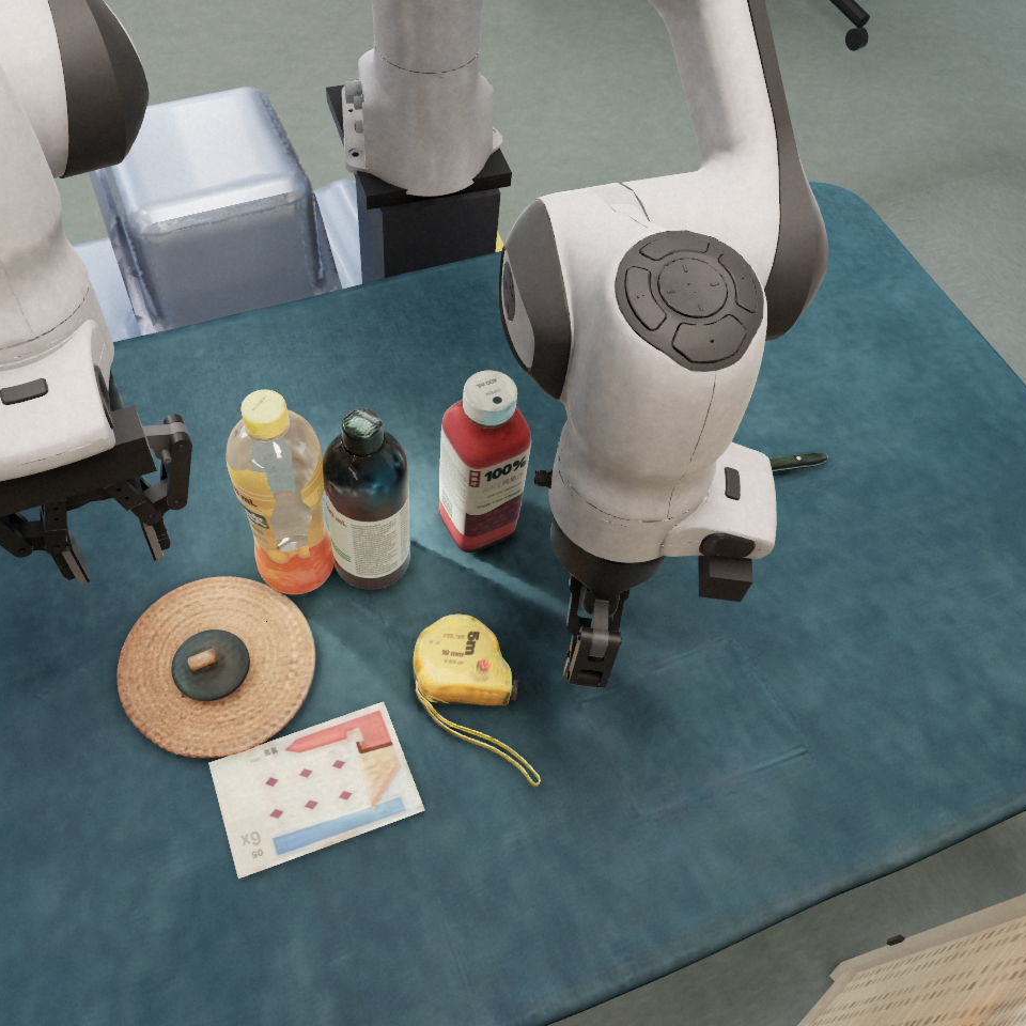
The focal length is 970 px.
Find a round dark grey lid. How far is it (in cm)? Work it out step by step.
Position in the image: (210, 653)
Edge pixels: (172, 665), (250, 665)
Size in the image = 250 - 172 = 78 px
True size ≈ 6.1 cm
Depth = focal length × true size / size in the image = 970 × 6.1 / 78 = 75.9 cm
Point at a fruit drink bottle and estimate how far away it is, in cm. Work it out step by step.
Position in the image: (269, 477)
Edge pixels: (245, 512), (322, 495)
Size in the image = √((322 - 245)² + (512 - 495)²) = 79 px
True size ≈ 5.8 cm
Depth = focal length × true size / size in the image = 970 × 5.8 / 79 = 71.2 cm
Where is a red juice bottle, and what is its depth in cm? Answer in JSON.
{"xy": [496, 451], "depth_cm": 73.7}
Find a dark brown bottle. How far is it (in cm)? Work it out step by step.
Position in the image: (359, 518)
Edge pixels: (327, 512), (409, 508)
Size in the image = √((409 - 327)² + (512 - 508)²) = 82 px
True size ≈ 6.3 cm
Depth = focal length × true size / size in the image = 970 × 6.3 / 82 = 74.5 cm
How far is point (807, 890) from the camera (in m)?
0.717
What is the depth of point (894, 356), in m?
1.010
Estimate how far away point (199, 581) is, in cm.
82.0
